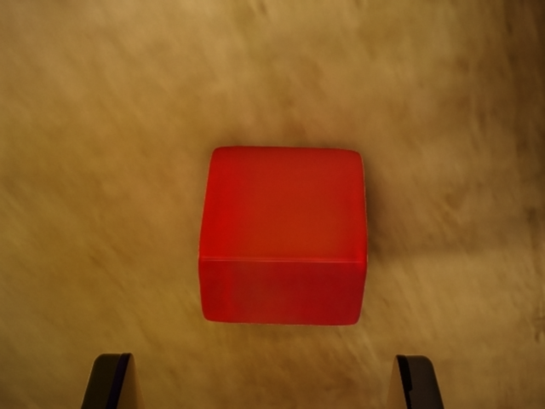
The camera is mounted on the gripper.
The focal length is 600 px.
<question>In this wrist-cam shot, is the spot at column 98, row 18 on the left or the right side of the fingers?</question>
<answer>left</answer>
<question>is the spot at column 84, row 290 on the gripper's right side
Reply YES or NO.</question>
<answer>NO</answer>
<question>how far is the hand from the red cube at the finger tips
Answer in cm. Roughly is fine. Write numbers in words.</question>
<answer>three centimetres</answer>
<question>Estimate the straight-line distance from the gripper tips to the spot at column 249, row 158. Answer in cm. Roughly is fine. Write numbers in words.</question>
<answer>five centimetres</answer>
<question>How far forward is the spot at column 84, row 290, measured from the fingertips along where the gripper points? Answer in cm. Roughly is fine. Write numbers in words.</question>
<answer>five centimetres</answer>
<question>Along the tool's pointing axis, how far past the tip is the spot at column 98, row 18? Answer in cm. Roughly is fine. Write numbers in words.</question>
<answer>five centimetres</answer>
